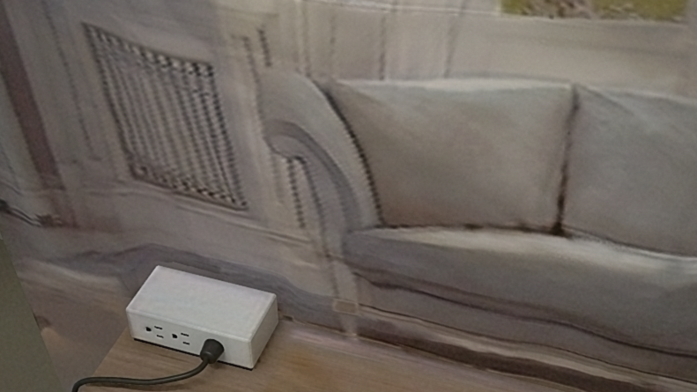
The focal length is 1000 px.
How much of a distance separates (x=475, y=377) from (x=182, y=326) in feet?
0.99

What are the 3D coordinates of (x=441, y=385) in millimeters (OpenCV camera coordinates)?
(94, 193, 1015)

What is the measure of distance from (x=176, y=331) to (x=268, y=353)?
9.7 centimetres

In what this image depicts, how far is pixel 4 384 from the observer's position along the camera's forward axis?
2129mm

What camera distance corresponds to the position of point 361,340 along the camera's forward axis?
106.2cm

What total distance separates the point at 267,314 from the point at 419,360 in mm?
165

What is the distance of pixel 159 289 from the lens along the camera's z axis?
1060 mm

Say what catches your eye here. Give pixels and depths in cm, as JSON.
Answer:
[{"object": "white power box", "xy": [193, 312], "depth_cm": 103.4}]

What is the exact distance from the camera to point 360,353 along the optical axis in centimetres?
104.8

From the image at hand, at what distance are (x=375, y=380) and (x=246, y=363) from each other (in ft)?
0.44

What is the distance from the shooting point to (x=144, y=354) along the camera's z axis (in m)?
1.05

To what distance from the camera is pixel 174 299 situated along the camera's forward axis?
1.05 m

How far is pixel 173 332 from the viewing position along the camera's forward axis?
1035 millimetres

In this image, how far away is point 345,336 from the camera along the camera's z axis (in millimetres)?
1066

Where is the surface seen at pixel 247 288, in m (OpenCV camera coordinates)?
(-0.106, 0.098, 1.059)
